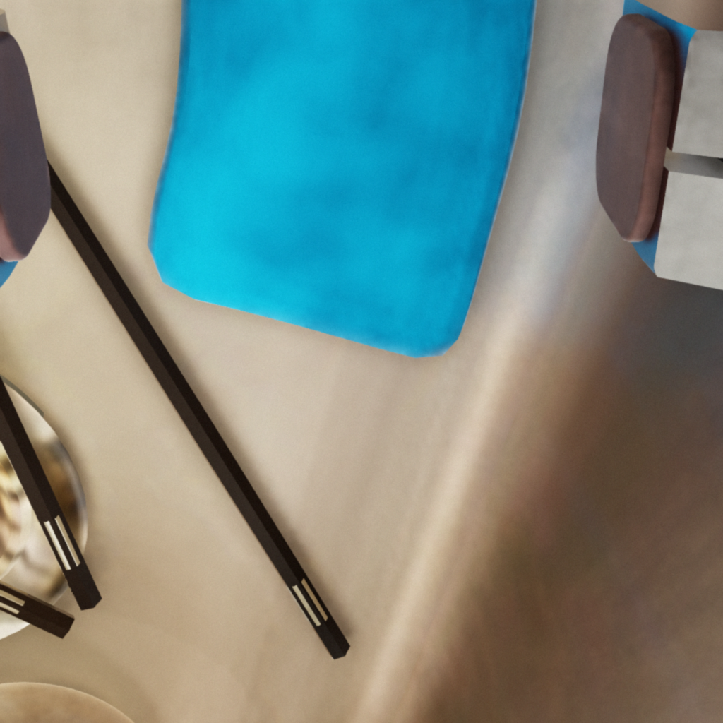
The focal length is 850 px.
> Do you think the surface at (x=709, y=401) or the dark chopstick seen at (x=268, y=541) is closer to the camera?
surface at (x=709, y=401)
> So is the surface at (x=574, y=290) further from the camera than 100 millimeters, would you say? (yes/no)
yes
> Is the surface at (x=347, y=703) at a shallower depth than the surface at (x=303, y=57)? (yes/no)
no
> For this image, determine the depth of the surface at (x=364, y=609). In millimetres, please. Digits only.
273
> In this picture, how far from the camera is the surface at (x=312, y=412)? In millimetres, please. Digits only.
240
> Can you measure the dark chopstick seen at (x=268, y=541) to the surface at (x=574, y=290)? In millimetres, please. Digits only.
114
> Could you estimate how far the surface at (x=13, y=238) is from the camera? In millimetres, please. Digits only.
120
